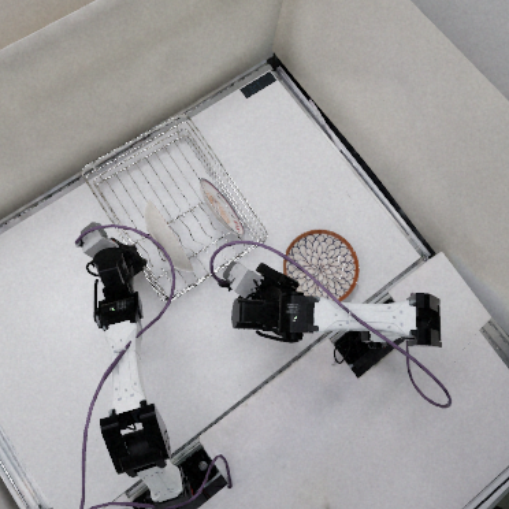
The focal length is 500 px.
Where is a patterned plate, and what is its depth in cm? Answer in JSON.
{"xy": [220, 208], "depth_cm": 129.0}
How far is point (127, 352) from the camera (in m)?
0.91
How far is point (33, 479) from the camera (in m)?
1.18
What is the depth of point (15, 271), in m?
1.26
